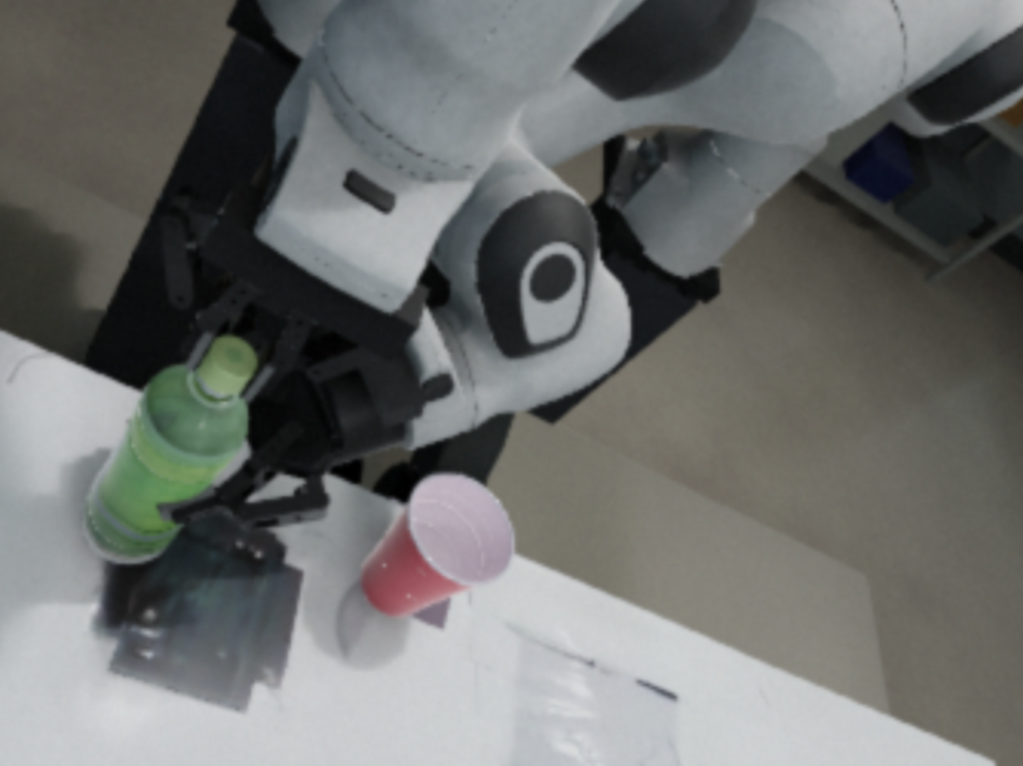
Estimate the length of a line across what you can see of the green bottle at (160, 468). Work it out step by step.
Real size: about 6.0 cm
Endpoints: (117, 445), (202, 491)
Apparent size = sqrt((202 - 117)^2 + (491 - 445)^2) = 97 px
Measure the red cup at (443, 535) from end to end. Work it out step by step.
Real size: about 12.5 cm
Endpoints: (361, 567), (505, 512)
Apparent size = sqrt((505 - 361)^2 + (567 - 512)^2) = 154 px
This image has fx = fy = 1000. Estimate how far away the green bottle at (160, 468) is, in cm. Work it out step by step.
Distance = focal length * real size / apparent size = 1000 * 6.0 / 97 = 61.9 cm
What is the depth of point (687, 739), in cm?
91.1
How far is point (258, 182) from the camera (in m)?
0.449
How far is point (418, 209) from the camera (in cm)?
39.5
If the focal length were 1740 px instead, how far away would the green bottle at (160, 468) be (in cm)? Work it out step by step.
Distance = focal length * real size / apparent size = 1740 * 6.0 / 97 = 107.6 cm
